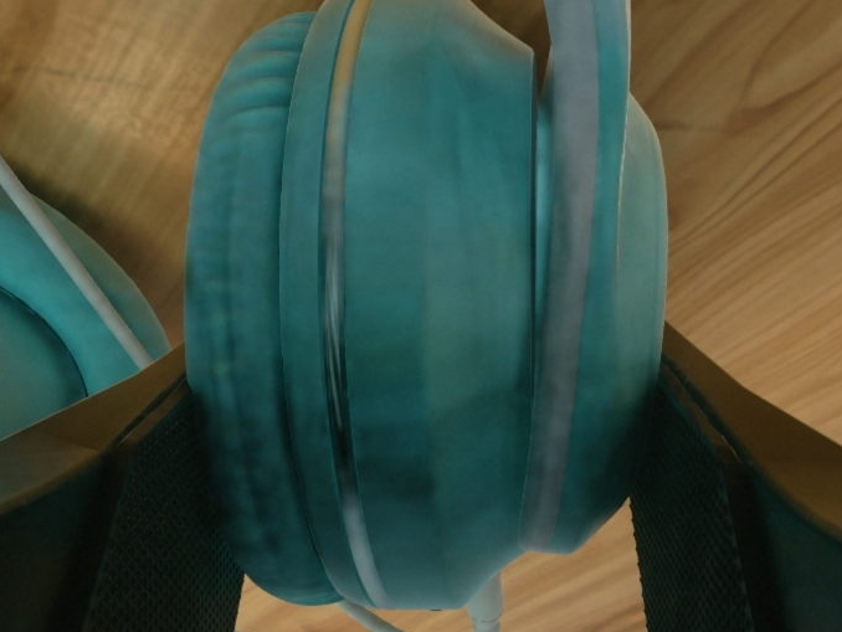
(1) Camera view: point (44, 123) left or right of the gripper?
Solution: For alignment with point (44, 123), the direction of travel is left.
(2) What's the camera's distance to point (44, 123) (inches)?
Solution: Point (44, 123) lies at roughly 7.0 in from the camera.
